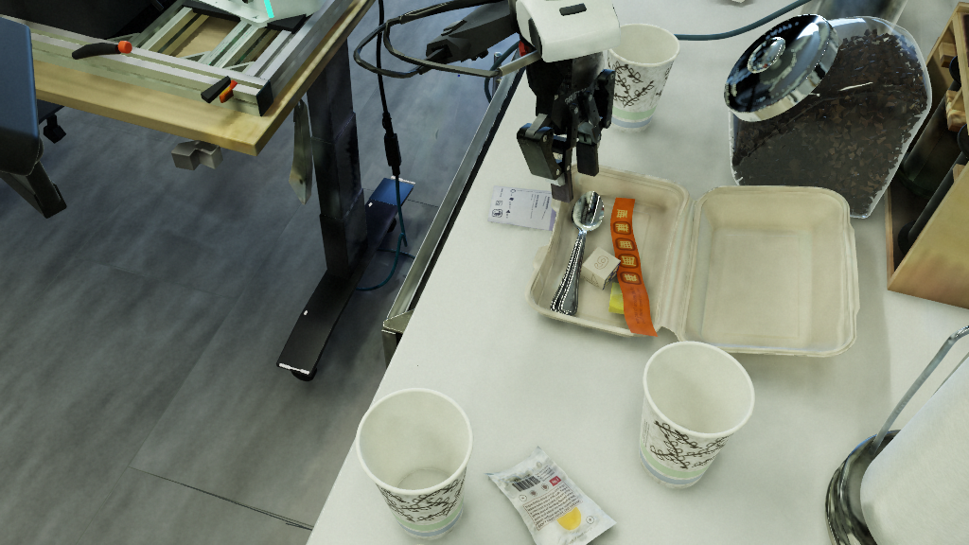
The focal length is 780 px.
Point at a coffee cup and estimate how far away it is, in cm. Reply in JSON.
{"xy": [406, 457], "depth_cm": 66.5}
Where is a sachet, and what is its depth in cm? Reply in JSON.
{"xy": [526, 484], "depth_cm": 67.9}
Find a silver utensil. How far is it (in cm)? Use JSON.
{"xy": [560, 290], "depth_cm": 82.1}
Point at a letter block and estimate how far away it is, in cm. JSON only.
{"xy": [594, 267], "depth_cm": 81.6}
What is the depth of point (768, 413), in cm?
74.1
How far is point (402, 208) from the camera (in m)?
2.120
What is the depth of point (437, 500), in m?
0.587
